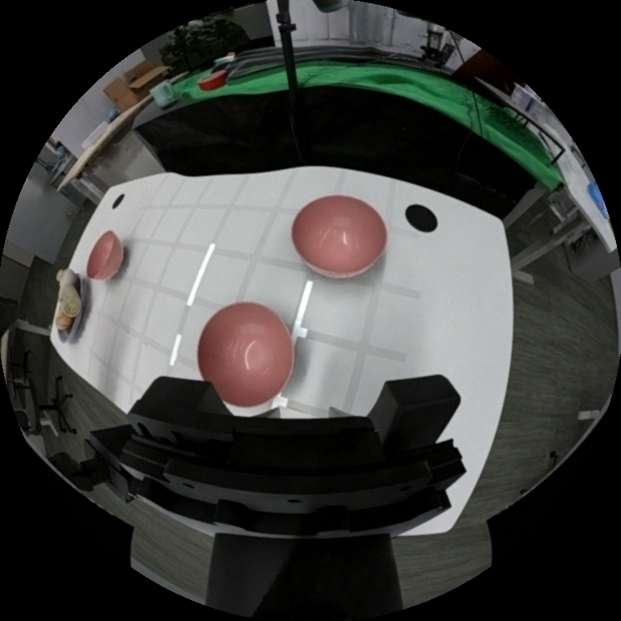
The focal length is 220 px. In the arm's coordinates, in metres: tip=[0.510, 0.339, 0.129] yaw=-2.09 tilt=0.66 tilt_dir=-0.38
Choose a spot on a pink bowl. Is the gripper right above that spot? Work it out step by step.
Pink bowl: at (259, 368)
Where the gripper would land: (314, 391)
Gap right in the image: about -0.071 m
Gap up in the image: about 0.030 m
Image right, in the arm's axes = (cos(yaw), sin(yaw)) = (cos(-2.09), sin(-2.09)) = (-0.496, -0.868)
Image up, in the arm's axes = (-sin(yaw), cos(yaw)) = (0.868, -0.496)
Move = gap right * image right + gap up * image up = -0.071 * (-0.496, -0.868) + 0.030 * (0.868, -0.496) = (0.061, 0.047) m
New position = tip + move = (0.510, 0.339) + (0.061, 0.047) = (0.571, 0.386) m
Distance to move = sqrt(0.061^2 + 0.047^2) = 0.077 m
Lined up (within 0.02 m)? 0.077 >= 0.02, so no
